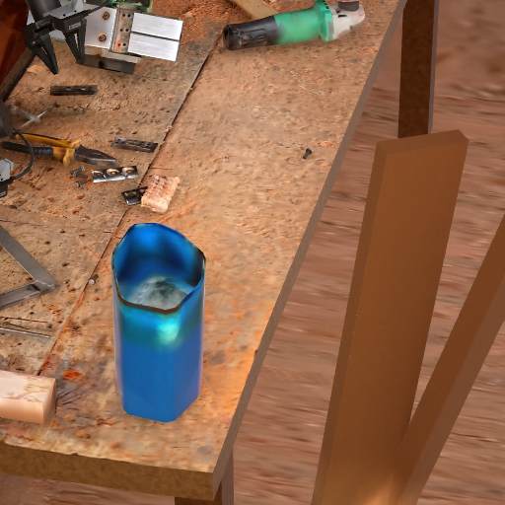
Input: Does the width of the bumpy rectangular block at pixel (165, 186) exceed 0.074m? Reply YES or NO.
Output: NO
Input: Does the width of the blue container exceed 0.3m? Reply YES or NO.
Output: NO
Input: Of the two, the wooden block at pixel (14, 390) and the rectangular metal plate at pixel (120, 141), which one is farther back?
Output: rectangular metal plate
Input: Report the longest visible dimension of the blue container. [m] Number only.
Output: 0.32
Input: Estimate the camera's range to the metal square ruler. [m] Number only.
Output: 3.59
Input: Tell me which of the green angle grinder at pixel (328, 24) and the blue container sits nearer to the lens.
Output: blue container
